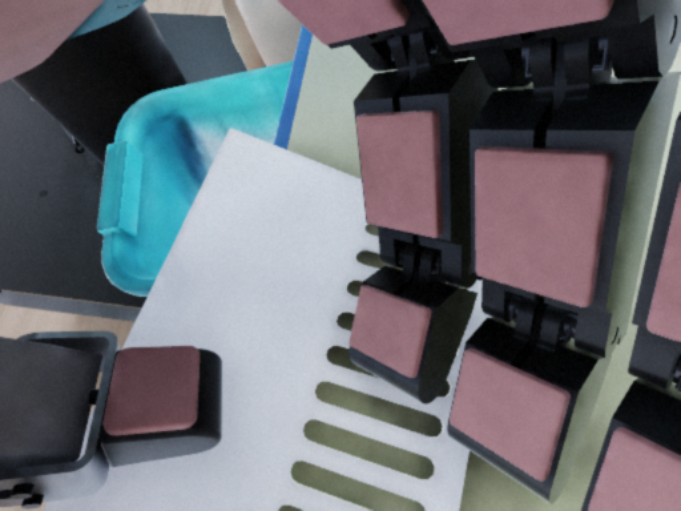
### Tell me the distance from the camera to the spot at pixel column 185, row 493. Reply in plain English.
Close to 0.118 m.

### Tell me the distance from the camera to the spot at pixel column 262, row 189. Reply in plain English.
Close to 0.156 m.

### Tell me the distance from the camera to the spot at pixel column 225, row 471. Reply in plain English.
Close to 0.120 m.

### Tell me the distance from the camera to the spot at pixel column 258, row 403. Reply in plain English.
Close to 0.126 m.

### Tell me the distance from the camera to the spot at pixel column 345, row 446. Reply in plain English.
Close to 0.123 m.

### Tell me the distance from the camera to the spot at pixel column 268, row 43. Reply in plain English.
Close to 0.341 m.

